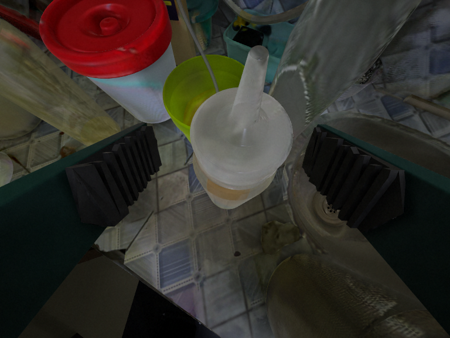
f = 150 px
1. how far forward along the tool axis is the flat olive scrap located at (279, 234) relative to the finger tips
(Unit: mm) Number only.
91
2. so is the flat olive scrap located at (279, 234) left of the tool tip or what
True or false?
false
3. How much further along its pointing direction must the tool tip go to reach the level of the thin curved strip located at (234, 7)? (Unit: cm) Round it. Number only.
37
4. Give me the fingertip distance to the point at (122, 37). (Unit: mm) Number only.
235
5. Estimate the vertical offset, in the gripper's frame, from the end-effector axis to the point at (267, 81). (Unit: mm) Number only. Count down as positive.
-22
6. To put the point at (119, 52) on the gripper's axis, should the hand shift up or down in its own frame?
up
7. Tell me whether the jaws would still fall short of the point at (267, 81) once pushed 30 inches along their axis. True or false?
false
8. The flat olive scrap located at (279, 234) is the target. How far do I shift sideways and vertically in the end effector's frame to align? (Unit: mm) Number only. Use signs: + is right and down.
[93, 205]
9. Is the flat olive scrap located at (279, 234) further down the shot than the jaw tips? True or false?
true
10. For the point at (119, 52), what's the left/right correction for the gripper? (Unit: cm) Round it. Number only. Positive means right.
-13
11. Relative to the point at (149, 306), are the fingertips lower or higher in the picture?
higher
